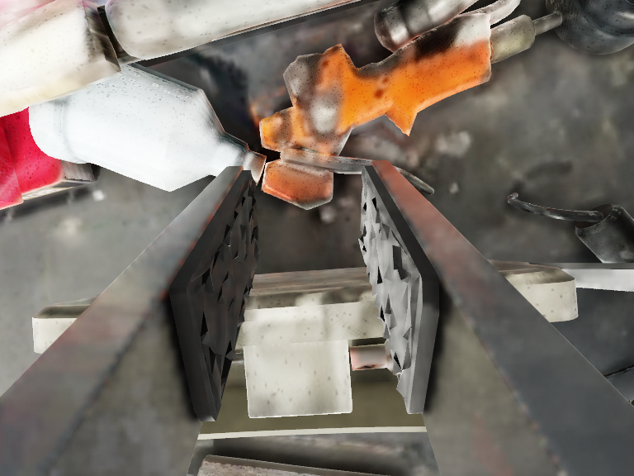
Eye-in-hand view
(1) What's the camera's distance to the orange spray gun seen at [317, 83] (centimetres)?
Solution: 19.1
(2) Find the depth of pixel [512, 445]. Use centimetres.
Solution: 2.7
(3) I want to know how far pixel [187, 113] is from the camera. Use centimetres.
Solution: 16.8
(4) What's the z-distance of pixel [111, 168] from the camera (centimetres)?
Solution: 18.1
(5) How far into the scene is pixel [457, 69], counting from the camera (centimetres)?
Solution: 19.6
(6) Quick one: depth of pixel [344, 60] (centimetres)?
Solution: 19.3
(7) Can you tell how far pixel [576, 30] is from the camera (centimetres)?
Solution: 20.5
